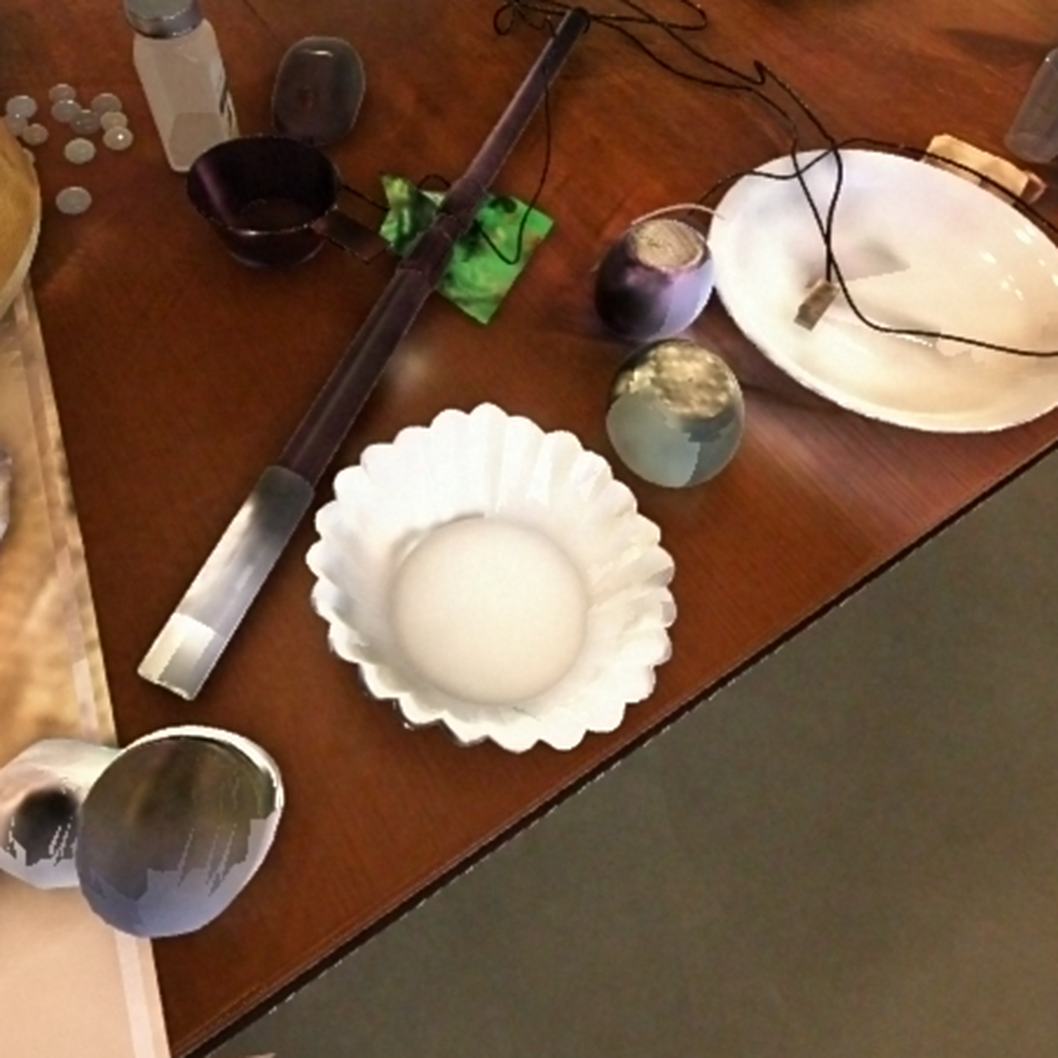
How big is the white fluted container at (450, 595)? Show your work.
Actual span ≈ 15.5 cm
Edge pixels: (384, 444), (602, 730)
Span in the image = √((602 - 384)² + (730 - 444)²) = 360 px
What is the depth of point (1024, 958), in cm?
98.2
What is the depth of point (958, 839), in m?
1.05
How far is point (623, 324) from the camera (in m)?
0.45
